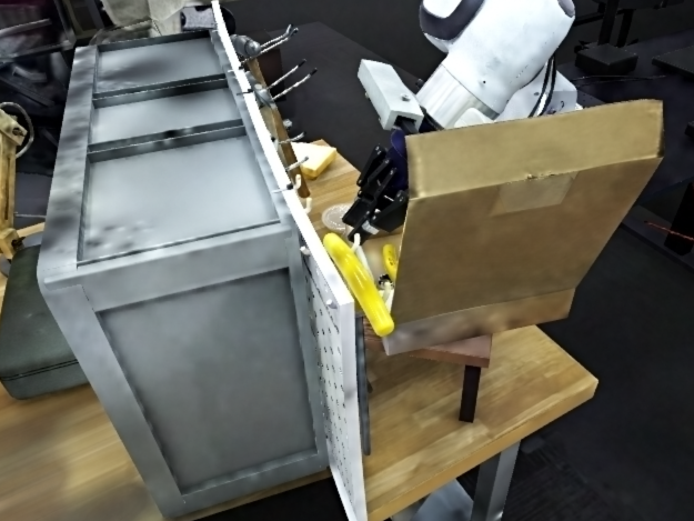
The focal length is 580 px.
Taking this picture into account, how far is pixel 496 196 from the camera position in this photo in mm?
505

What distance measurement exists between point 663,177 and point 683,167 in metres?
0.069

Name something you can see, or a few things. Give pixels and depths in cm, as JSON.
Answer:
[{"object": "stand", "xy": [478, 359], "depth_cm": 69.9}, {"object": "wooden desk lamp", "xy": [4, 173], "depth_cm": 106.1}, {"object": "brown cardboard box", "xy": [469, 250], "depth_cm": 57.2}]

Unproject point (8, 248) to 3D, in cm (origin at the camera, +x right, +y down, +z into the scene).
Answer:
(-61.1, -2.2, 106.2)

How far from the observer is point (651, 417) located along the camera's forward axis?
163.0 cm

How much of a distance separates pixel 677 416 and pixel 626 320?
388 millimetres

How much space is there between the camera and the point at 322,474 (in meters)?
0.749

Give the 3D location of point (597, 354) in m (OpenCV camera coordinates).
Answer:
(0.805, 0.303, 1.820)

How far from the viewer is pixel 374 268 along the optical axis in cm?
83.1

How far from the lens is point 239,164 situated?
23.95 inches

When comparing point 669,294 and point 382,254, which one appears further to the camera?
point 669,294

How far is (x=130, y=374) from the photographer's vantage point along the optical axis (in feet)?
1.840

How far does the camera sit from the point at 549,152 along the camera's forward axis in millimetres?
491

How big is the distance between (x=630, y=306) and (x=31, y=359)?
183.8 cm

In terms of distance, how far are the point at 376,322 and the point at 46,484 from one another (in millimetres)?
581

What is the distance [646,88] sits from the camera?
1.539m

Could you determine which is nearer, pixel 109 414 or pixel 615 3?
pixel 109 414

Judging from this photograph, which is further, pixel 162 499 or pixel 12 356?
pixel 12 356
